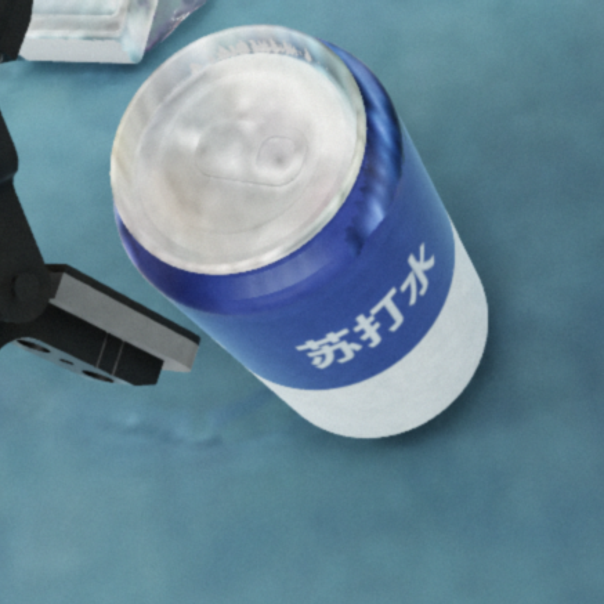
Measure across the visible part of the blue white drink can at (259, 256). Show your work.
Physical span ≈ 6.2 cm
Edge pixels: (169, 301), (428, 173)
Span in the image = √((428 − 169)² + (301 − 173)²) = 289 px
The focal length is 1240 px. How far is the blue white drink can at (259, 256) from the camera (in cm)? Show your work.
Distance = focal length × physical span ÷ span in the image = 1240 × 6.2 ÷ 289 = 26.6 cm
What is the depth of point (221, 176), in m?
0.249
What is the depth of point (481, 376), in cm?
34.2
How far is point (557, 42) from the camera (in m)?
0.363
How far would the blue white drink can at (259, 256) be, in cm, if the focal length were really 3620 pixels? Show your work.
Distance = focal length × physical span ÷ span in the image = 3620 × 6.2 ÷ 289 = 77.7 cm
